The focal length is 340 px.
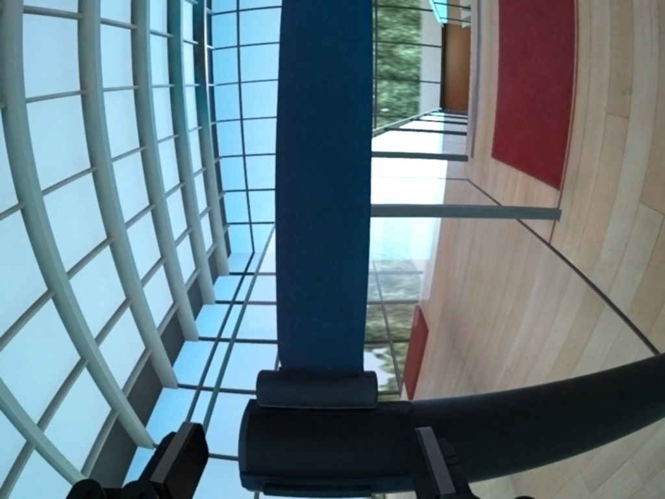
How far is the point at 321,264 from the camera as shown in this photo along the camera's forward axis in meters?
0.170

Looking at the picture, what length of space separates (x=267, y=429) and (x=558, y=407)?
18.3 centimetres

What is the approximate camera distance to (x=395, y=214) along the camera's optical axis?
3.429 ft

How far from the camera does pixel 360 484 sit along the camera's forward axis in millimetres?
153

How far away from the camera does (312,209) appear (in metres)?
0.165

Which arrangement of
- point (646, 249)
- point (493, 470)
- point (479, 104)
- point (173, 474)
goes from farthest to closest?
point (479, 104) → point (646, 249) → point (493, 470) → point (173, 474)

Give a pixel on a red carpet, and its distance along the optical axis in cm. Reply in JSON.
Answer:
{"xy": [536, 106], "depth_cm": 112.4}

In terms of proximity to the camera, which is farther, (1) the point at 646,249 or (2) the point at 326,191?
(1) the point at 646,249

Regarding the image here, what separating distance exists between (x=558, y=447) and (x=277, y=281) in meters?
0.207

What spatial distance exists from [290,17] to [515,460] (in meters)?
0.285

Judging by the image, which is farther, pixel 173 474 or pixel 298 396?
pixel 298 396

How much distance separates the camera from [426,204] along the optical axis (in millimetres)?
1055

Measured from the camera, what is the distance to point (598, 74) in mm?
727

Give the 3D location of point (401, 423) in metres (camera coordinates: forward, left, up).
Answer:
(0.171, -0.039, -0.099)

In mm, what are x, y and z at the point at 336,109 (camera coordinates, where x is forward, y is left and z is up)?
(157, -2, 69)

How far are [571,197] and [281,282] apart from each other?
47.26 inches

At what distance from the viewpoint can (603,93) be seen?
0.726 m

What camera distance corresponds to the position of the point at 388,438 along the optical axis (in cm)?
16.5
